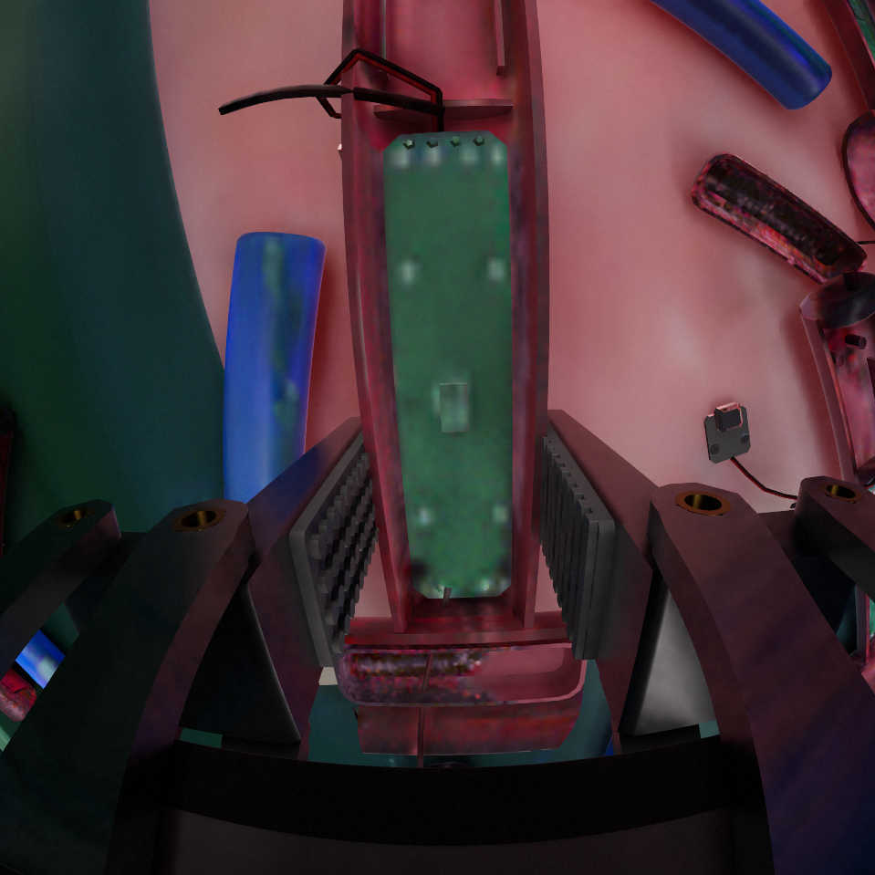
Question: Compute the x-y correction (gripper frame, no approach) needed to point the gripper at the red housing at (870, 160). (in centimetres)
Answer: 15.1 cm right / 10.7 cm up

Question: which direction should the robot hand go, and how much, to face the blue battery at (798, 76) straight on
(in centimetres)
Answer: 10.2 cm right / 11.8 cm up

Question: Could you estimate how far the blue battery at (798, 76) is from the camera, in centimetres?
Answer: ~8.2 cm

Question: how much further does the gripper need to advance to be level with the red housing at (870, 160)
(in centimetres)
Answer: ~3.4 cm

